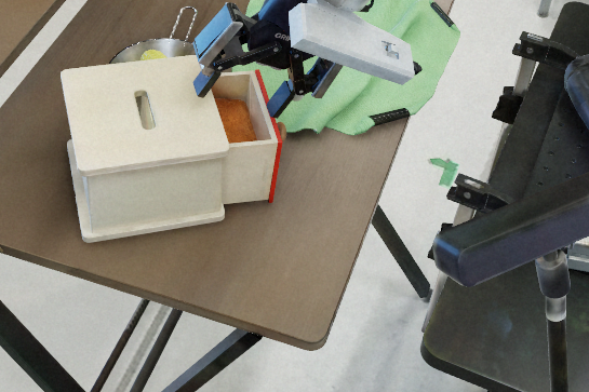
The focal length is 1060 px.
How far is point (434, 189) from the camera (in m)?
2.148
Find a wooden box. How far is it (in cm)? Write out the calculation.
Location: (147, 160)
Edges: (69, 157), (282, 122)
Apparent span = sqrt((282 - 69)^2 + (157 - 122)^2) = 216 px
Physical span: about 22.2 cm
Distance = focal length * physical span / apparent span = 1060 * 22.2 / 216 = 108.9 cm
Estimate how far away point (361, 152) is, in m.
1.220
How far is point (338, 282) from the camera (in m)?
1.081
